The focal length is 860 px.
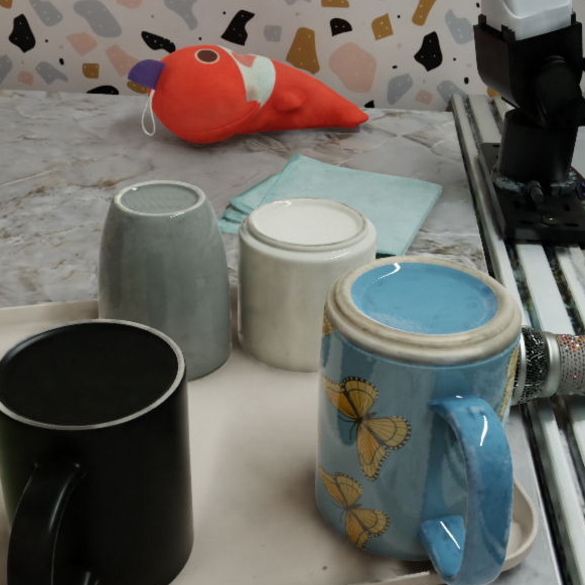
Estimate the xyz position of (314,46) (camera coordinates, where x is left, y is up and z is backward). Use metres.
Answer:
(-0.027, 0.298, -1.054)

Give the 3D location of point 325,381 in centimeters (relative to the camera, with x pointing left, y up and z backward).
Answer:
(-1.5, -3.9, -37.8)

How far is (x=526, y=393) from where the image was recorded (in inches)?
19.10

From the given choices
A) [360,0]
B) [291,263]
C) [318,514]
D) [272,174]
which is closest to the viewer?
[318,514]

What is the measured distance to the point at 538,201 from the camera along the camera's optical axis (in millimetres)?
714

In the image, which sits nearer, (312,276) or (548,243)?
(312,276)

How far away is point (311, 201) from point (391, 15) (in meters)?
0.567

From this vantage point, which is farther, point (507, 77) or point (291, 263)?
point (507, 77)

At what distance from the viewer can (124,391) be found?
0.341m

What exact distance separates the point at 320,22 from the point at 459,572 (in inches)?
32.48

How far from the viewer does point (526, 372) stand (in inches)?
18.75

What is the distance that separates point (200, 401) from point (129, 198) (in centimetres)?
12.2

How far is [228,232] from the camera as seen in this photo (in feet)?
2.287

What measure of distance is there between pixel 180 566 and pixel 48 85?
856 mm

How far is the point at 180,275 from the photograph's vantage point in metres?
0.475

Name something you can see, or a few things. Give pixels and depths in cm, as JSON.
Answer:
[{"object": "blue mug", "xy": [388, 440], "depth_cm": 36.0}, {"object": "black mug", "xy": [128, 445], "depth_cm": 32.4}]

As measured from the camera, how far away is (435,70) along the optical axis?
1.054 meters

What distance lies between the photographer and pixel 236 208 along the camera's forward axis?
2.389 feet
